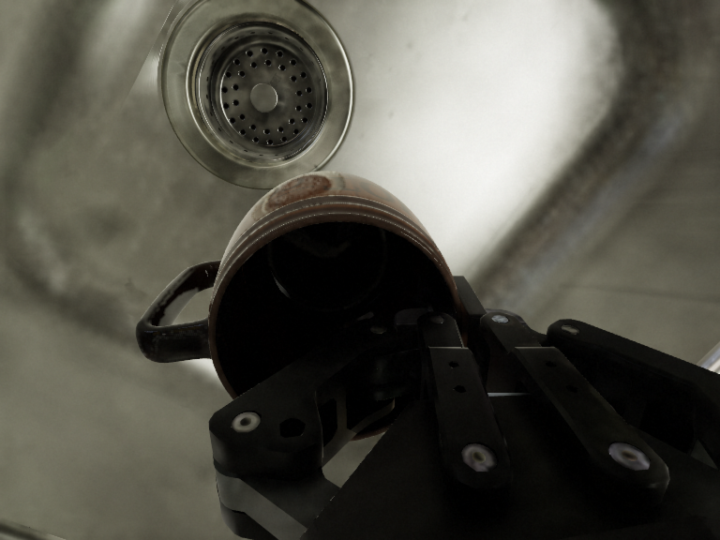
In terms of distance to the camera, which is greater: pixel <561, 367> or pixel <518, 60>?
Pixel <518, 60>.
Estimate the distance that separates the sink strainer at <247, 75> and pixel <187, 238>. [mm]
118 millimeters.
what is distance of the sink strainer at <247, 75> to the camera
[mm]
280 millimeters.
